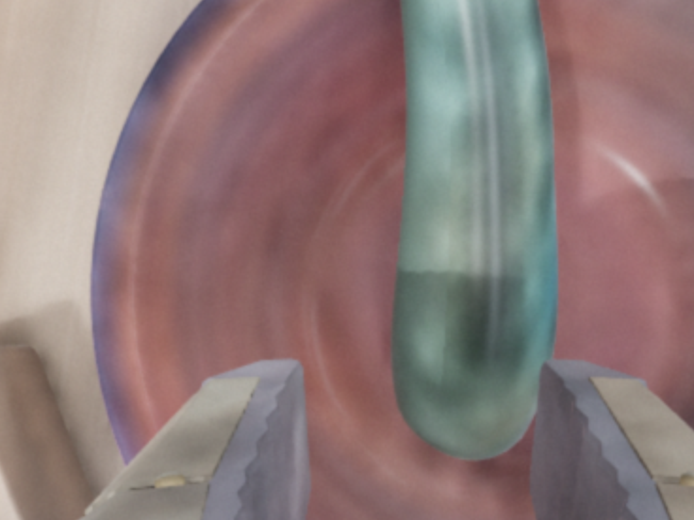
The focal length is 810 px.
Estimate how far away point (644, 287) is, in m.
0.202
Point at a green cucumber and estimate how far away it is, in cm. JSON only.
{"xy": [481, 27], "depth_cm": 13.8}
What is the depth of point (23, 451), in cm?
18.9
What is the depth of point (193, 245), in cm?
16.5
